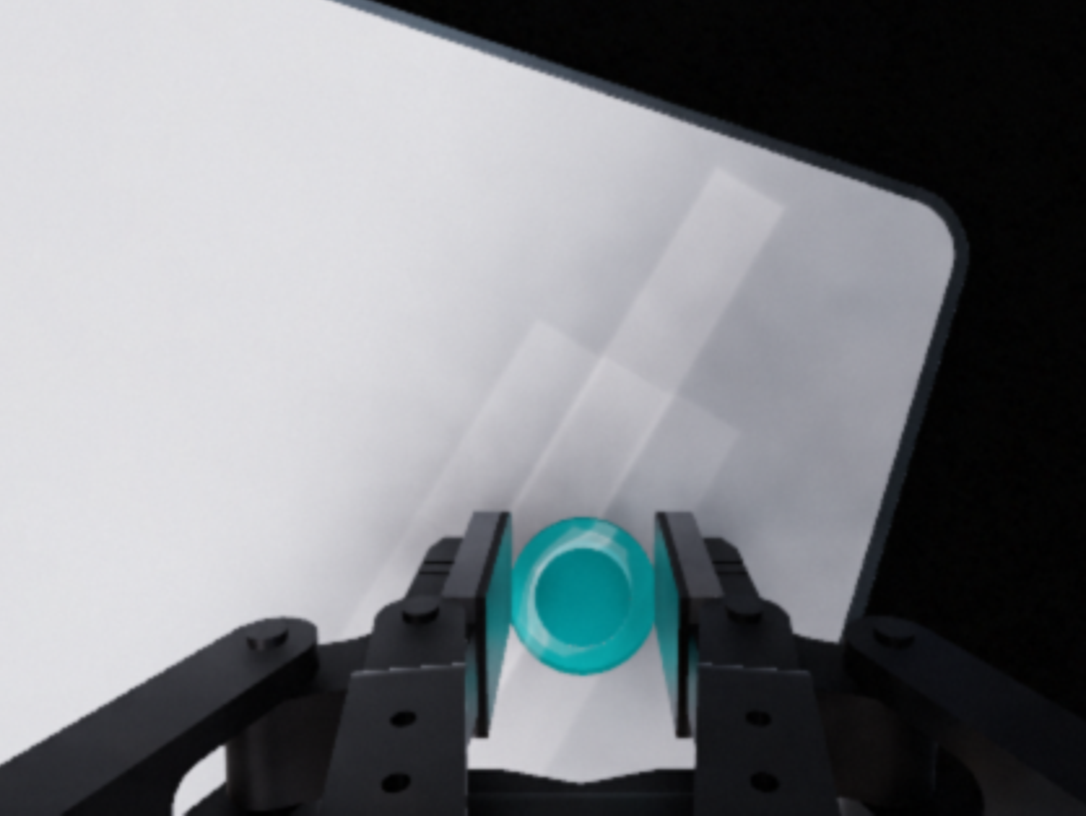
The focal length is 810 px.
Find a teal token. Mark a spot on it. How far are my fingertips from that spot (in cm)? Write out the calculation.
Where the fingertips would meet: pixel (583, 575), depth ≈ 14.8 cm
Teal token: pixel (598, 591), depth ≈ 15.2 cm
Forward = object depth − fingertip depth = 15.2 − 14.8 = 0.4 cm
Right of the fingertips ≈ 0.3 cm
Down from the fingertips ≈ 0.4 cm
Distance = √(forward² + right² + down²) = √(0.4² + 0.3² + 0.4²) = 0.6 cm
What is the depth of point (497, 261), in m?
0.173
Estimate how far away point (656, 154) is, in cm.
17.6
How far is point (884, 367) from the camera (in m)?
0.171
